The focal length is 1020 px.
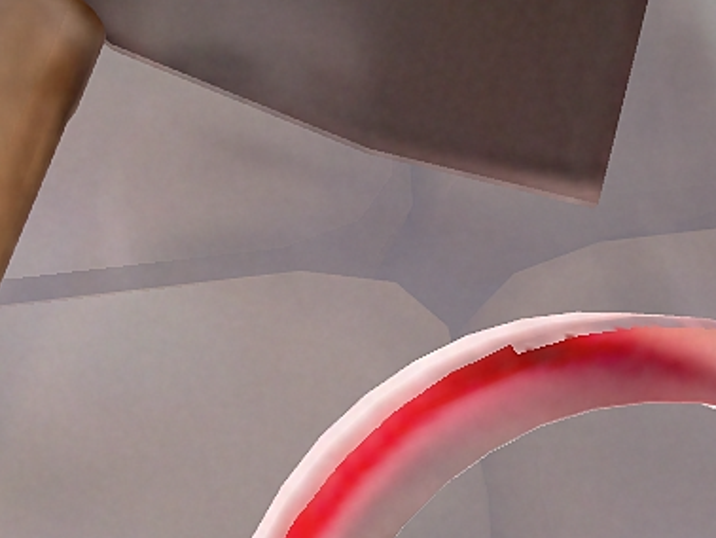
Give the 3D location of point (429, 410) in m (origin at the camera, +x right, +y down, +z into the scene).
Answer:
(0.008, 0.015, 0.109)

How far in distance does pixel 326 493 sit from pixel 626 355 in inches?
1.42

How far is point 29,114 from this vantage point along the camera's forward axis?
5.52 inches

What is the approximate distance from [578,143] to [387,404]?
0.068 meters

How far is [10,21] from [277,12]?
1.79 inches

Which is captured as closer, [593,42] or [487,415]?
[487,415]

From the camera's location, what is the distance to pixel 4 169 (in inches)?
5.43

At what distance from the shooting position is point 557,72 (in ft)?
0.547

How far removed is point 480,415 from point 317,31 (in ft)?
0.264

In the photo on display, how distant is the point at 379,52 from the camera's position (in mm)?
165

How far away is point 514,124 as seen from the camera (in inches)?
6.46

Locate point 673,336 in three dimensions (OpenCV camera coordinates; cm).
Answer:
(3.5, 0.7, 11.4)

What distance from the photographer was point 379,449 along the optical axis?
10.7cm

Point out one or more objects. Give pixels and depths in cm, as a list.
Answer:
- tape roll (555, 372): 11.2 cm

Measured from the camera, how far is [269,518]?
0.391 ft

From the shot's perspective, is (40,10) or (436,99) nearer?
(40,10)

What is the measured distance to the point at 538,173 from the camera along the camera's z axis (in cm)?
16.3

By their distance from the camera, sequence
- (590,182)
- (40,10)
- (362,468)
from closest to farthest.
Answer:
1. (362,468)
2. (40,10)
3. (590,182)
